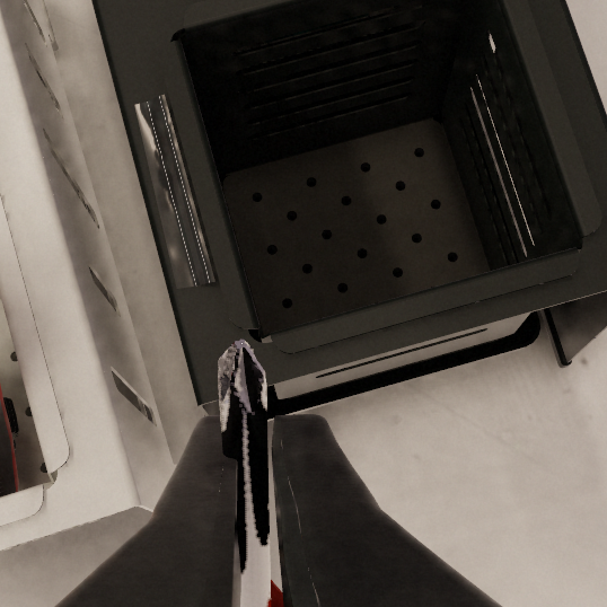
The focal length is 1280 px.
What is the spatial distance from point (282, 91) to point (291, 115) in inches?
0.82

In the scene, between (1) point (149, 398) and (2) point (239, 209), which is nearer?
(1) point (149, 398)

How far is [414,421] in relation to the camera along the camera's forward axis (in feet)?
1.351

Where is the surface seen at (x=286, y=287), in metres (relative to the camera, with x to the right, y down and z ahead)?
(-0.005, -0.005, 0.403)

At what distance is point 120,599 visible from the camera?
0.316 feet

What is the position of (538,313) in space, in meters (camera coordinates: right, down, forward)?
(0.077, 0.003, 0.418)

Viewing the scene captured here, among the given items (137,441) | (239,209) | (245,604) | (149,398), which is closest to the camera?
(245,604)

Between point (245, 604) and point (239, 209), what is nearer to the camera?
point (245, 604)

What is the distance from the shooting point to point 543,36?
299 millimetres

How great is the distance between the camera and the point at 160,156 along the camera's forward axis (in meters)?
0.294

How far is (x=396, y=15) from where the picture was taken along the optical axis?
0.325m

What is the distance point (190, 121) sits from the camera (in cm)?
29.5

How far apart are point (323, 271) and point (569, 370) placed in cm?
8.6

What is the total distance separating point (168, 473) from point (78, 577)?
60mm

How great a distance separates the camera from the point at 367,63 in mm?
352

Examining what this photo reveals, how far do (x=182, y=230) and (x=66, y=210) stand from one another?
37 mm

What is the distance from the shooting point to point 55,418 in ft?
0.922

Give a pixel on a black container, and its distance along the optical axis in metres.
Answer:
(332, 266), 0.404 metres
